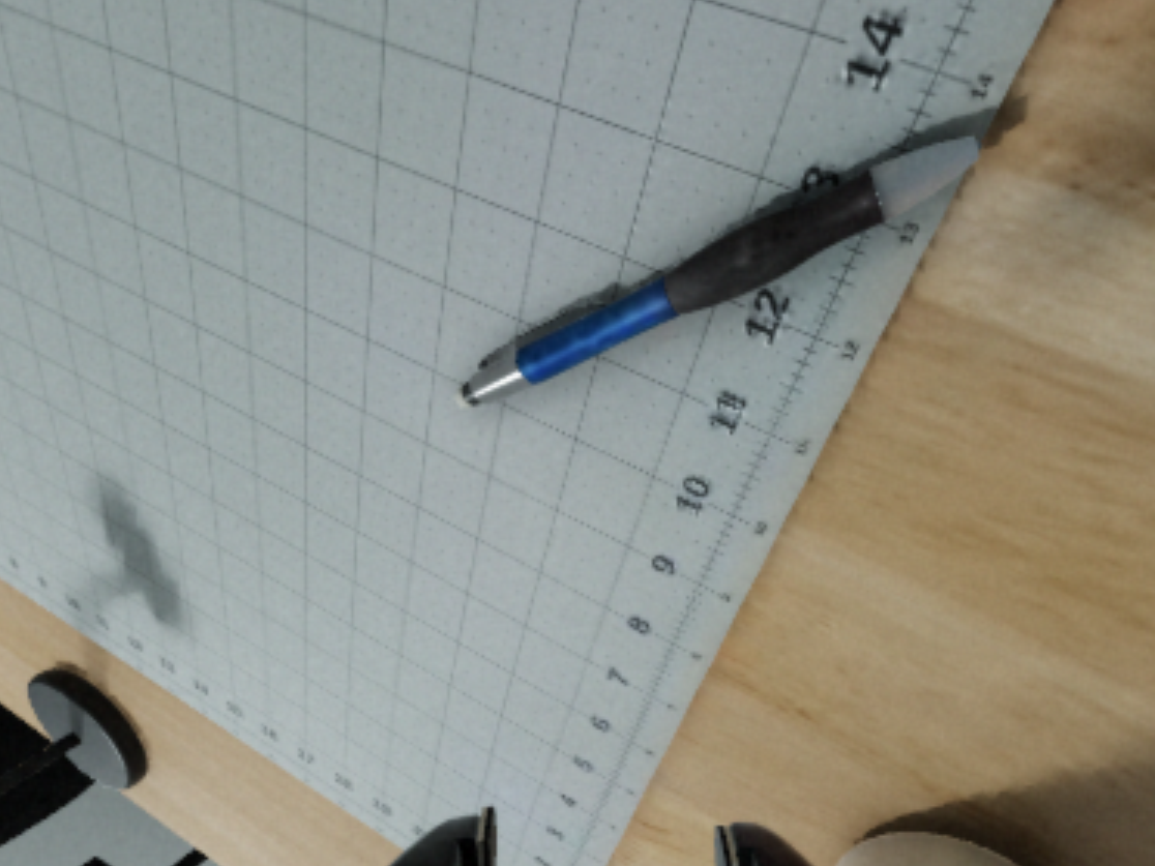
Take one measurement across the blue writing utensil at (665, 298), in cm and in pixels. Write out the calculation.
Actual size ~ 13.2 cm
Opposite edges: (456, 401), (980, 144)
Size in pixels = sqrt((980 - 456)**2 + (401 - 144)**2) = 584 px
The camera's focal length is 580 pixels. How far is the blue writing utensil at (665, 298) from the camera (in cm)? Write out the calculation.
Depth = focal length * actual size / size in pixels = 580 * 13.2 / 584 = 13.1 cm
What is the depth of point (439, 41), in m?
0.138
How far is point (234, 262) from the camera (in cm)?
19.0
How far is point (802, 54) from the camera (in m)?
0.114
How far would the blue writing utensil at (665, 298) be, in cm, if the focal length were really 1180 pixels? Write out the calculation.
Depth = focal length * actual size / size in pixels = 1180 * 13.2 / 584 = 26.7 cm
